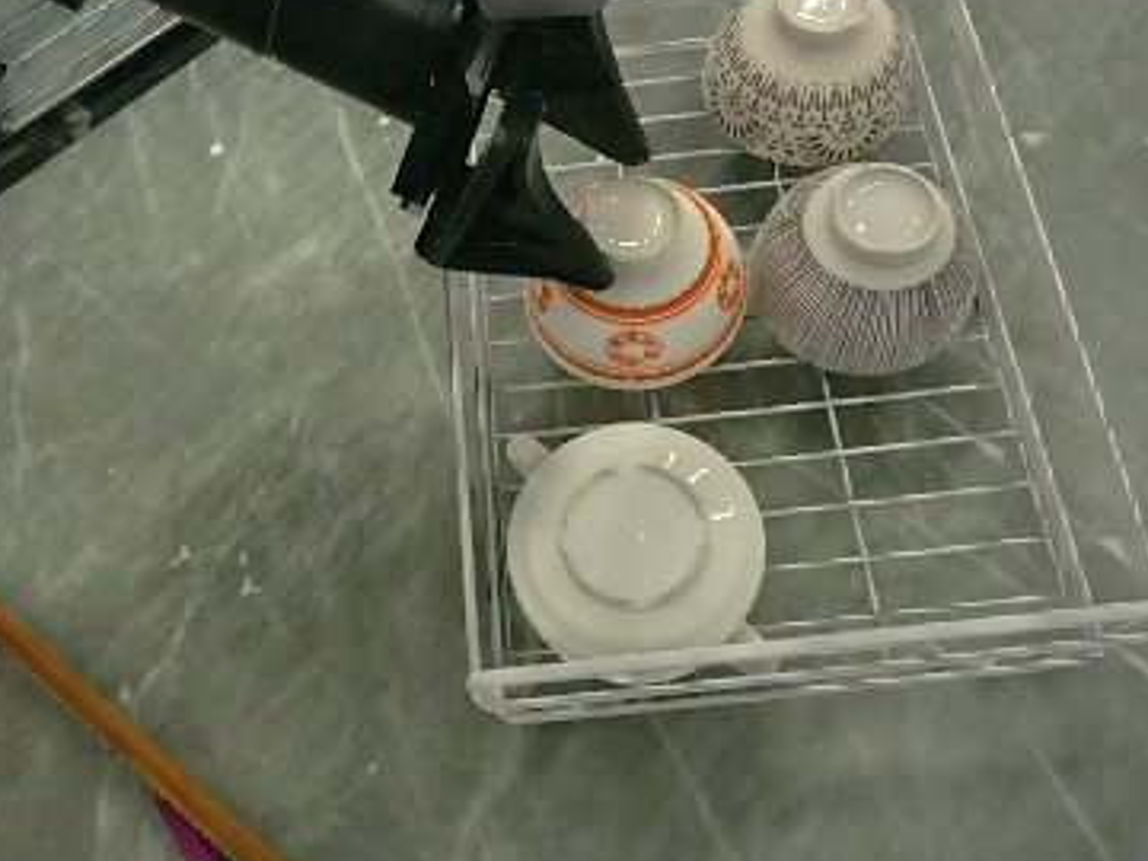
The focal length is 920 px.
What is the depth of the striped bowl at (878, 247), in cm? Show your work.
Actual span ~ 10.9 cm
Edges: (746, 269), (978, 269)
Span in pixels = 978 - 746 = 232 px
Distance = focal length * actual span / span in pixels = 920 * 10.9 / 232 = 43.2 cm
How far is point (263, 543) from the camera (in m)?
0.487
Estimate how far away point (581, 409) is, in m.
0.505
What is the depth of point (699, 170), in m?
0.559
